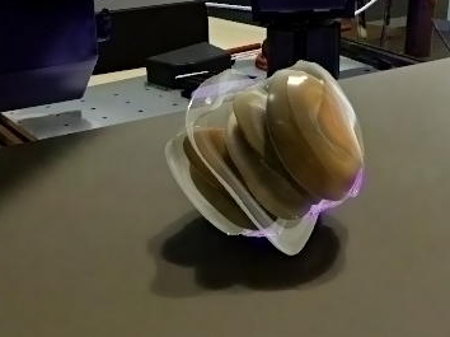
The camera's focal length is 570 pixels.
Input: In this image, is the wrapped food seen at (247, 165) narrower than 0.82 in?
Output: No
Input: Guess how far the wrapped food seen at (247, 165) is from the lens. [inches]
Output: 4.1 in
